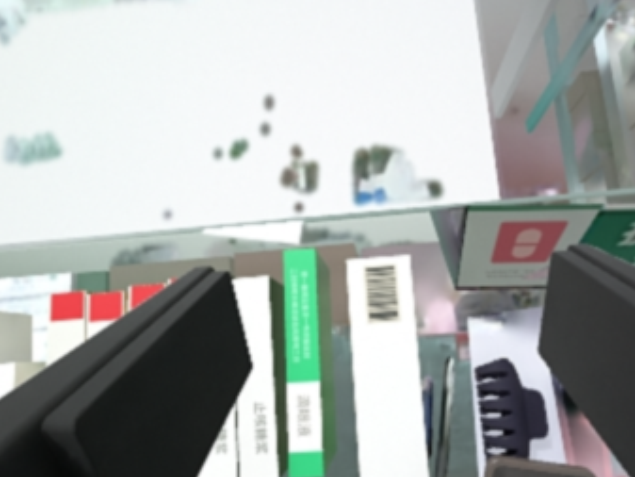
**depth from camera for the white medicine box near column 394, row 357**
19.0 centimeters.

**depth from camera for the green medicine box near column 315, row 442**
21.6 centimeters.

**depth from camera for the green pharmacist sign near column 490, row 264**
25.5 centimeters.

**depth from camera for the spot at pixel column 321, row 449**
21.4 centimeters.

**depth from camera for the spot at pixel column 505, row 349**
26.5 centimeters.

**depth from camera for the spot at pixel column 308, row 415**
22.2 centimeters.

